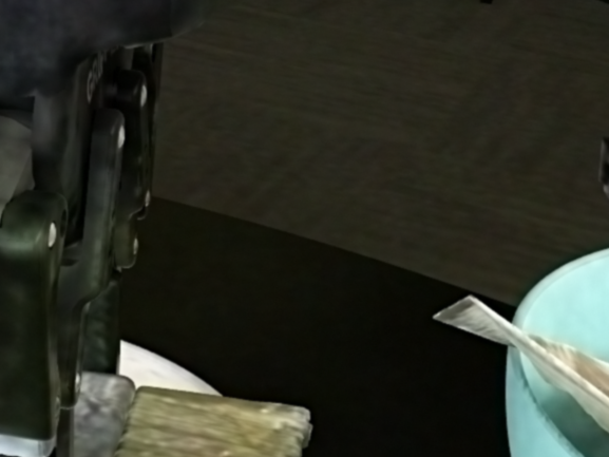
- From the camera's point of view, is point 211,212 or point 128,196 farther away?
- point 211,212
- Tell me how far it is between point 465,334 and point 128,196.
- ~174 millimetres
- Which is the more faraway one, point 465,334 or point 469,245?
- point 469,245
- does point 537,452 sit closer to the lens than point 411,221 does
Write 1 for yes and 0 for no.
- 1
